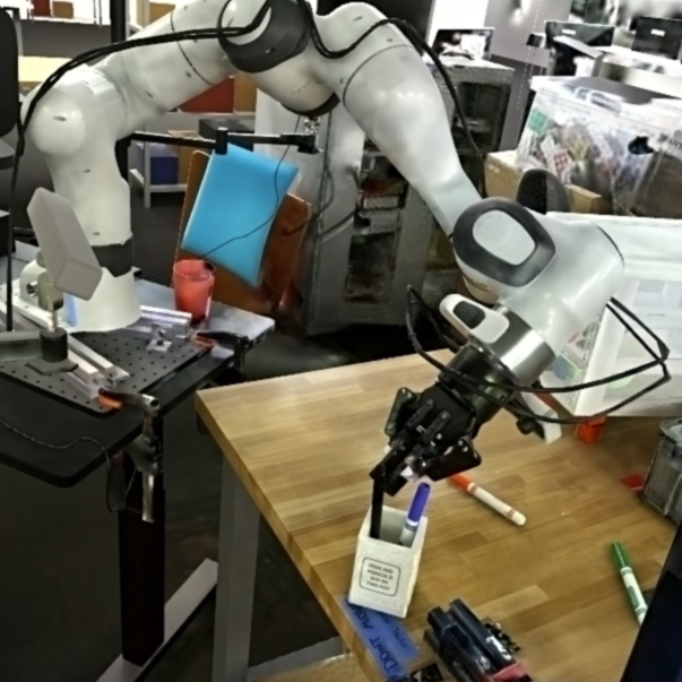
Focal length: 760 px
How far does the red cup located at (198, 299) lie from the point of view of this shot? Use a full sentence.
In this image, the depth of the red cup located at (198, 299) is roughly 143 cm.
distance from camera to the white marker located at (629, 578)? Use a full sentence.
The depth of the white marker located at (629, 578) is 94 cm.
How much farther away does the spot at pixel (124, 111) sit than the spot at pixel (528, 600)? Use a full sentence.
The distance from the camera to the spot at pixel (124, 111) exceeds that to the spot at pixel (528, 600) by 21 cm.
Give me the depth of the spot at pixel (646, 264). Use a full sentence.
In camera coordinates, the spot at pixel (646, 264) has a depth of 113 cm.
